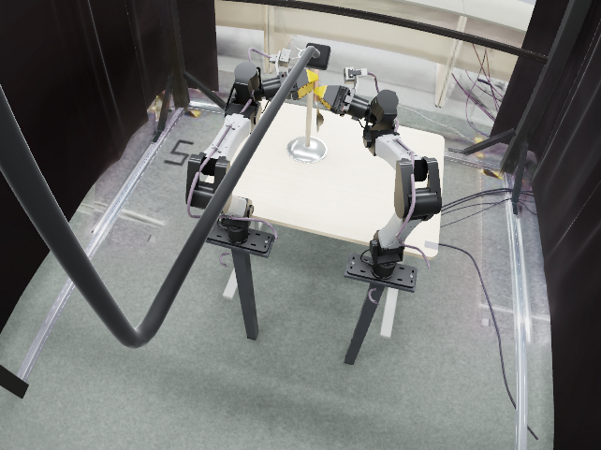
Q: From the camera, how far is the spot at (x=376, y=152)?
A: 1.08 m
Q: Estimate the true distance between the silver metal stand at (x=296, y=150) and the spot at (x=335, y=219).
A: 0.33 m
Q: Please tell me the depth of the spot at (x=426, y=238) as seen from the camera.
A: 1.35 m
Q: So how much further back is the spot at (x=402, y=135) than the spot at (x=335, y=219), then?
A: 0.27 m
